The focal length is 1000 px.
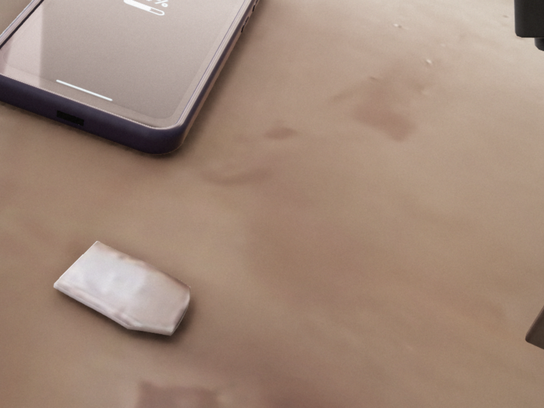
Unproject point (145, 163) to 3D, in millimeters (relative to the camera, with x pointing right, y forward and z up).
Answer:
(-48, 380, 15)

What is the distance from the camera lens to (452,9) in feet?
1.756

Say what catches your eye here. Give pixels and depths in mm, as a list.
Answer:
- small flat scrap (128,301): 319 mm

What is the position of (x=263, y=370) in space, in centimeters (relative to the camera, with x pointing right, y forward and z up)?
(-0.3, 32.1, -5.3)

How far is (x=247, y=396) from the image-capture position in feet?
1.023

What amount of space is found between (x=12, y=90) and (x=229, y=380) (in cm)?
14.3

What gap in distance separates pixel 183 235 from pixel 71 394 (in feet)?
0.264

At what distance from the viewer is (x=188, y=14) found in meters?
0.444

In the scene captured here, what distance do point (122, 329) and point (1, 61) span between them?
12.9 centimetres

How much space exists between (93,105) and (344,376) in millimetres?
141

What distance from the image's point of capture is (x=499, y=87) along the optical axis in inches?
19.21

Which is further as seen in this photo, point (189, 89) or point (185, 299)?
point (189, 89)

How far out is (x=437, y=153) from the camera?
0.434 m

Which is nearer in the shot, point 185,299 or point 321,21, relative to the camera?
point 185,299

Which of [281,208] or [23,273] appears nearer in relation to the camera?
[23,273]

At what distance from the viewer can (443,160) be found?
0.431 metres

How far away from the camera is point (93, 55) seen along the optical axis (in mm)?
403

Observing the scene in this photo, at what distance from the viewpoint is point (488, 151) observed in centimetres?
44.5
